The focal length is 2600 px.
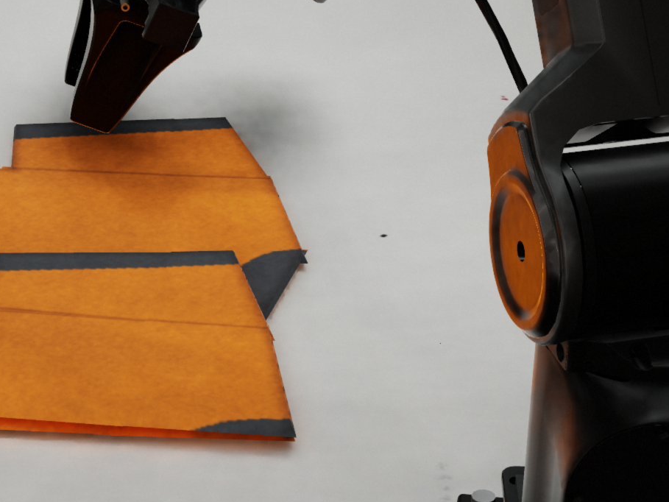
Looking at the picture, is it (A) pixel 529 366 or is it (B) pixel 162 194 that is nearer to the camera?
(A) pixel 529 366

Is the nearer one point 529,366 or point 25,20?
point 529,366

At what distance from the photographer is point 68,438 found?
103.5cm

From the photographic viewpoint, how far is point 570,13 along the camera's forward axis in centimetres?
84.7

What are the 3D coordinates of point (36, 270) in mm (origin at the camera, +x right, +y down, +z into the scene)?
(-130, 9, 1136)

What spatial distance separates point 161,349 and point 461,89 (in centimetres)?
31.6

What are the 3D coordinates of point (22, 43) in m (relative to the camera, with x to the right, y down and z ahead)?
(-0.165, -0.109, 1.373)

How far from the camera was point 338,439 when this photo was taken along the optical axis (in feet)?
3.410

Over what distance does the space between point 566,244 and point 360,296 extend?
1.106 ft

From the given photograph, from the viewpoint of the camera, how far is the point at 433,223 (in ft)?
3.952

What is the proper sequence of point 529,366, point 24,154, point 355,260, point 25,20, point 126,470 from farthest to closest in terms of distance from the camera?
point 25,20 > point 24,154 > point 355,260 > point 529,366 > point 126,470

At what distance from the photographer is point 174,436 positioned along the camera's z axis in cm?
103.2

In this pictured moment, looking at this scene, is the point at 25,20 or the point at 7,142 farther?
the point at 25,20

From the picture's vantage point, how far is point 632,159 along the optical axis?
0.835 meters

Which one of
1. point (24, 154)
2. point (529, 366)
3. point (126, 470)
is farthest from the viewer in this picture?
point (24, 154)

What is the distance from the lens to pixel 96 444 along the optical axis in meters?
1.032

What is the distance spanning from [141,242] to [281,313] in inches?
3.26

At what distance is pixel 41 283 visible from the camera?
1126mm

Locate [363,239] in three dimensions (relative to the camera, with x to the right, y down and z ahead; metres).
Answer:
(0.013, -0.005, 1.189)

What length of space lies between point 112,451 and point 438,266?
0.208 m

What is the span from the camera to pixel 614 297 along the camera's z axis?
32.40 inches

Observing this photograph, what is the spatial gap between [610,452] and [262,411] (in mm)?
240

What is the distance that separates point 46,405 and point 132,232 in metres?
0.158
